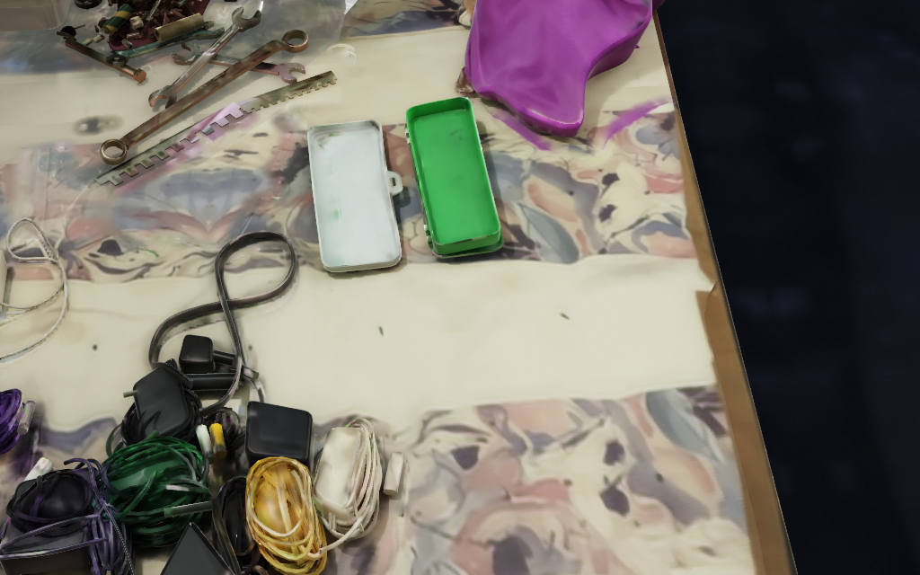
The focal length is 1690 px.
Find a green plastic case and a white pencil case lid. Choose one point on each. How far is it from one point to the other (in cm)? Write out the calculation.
Green plastic case: at (460, 164), depth ≈ 173.5 cm
White pencil case lid: at (345, 206), depth ≈ 171.2 cm
Difference in the image plane ≈ 12.5 cm
Depth difference = 173.5 − 171.2 = 2.3 cm
Distance = √(difference in the image plane² + depth difference²) = √(12.5² + 2.3²) = 12.7 cm
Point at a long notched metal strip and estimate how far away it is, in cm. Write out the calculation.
Pixel: (190, 135)
Opposite edges: (100, 185), (240, 108)
Size in pixels = √((240 − 100)² + (185 − 108)²) = 160 px
Physical size ≈ 17.6 cm
Distance = focal length × physical size ÷ size in pixels = 1690 × 17.6 ÷ 160 = 185.9 cm
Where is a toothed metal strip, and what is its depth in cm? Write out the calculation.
Pixel: (314, 84)
Opposite edges: (241, 108), (335, 76)
Size in pixels = √((335 − 241)² + (108 − 76)²) = 99 px
Physical size ≈ 10.9 cm
Distance = focal length × physical size ÷ size in pixels = 1690 × 10.9 ÷ 99 = 186.1 cm
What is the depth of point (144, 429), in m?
1.500
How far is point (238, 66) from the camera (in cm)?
183.9
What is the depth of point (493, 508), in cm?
146.7
